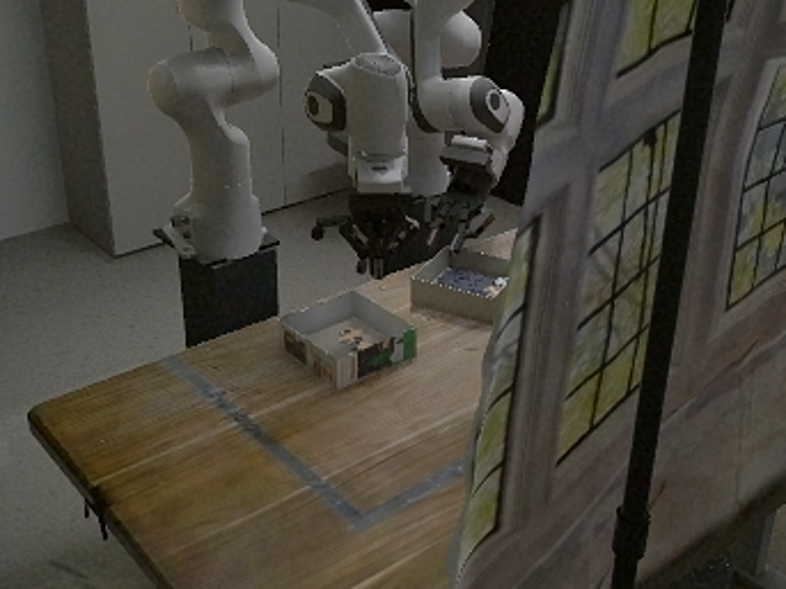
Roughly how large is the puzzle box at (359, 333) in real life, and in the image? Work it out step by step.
True size ≈ 18.2 cm
Opposite edges: (293, 359), (402, 318)
Size in pixels = √((402 - 293)² + (359 - 318)²) = 116 px
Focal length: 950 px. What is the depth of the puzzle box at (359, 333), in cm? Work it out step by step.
Distance = focal length × true size / size in pixels = 950 × 18.2 / 116 = 149.1 cm
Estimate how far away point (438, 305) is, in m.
1.606
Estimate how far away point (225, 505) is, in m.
1.169
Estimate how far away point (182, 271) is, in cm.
188.3
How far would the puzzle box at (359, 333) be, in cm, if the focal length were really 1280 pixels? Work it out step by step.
Distance = focal length × true size / size in pixels = 1280 × 18.2 / 116 = 200.8 cm
